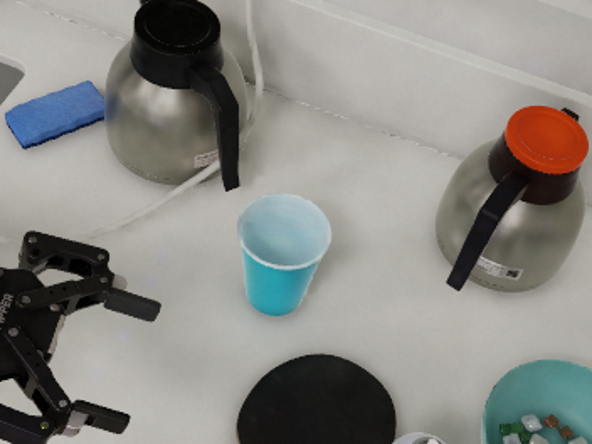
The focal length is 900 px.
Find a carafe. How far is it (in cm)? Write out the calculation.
Position in the image: (542, 221)
Endpoints: (443, 193), (571, 251)
Apparent size = √((571 − 443)² + (251 − 193)²) = 141 px
Actual size ≈ 16.0 cm
Distance from the camera = focal length × actual size ÷ apparent size = 900 × 16.0 ÷ 141 = 102.1 cm
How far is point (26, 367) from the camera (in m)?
0.584
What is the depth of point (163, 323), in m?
0.952
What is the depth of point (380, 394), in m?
0.940
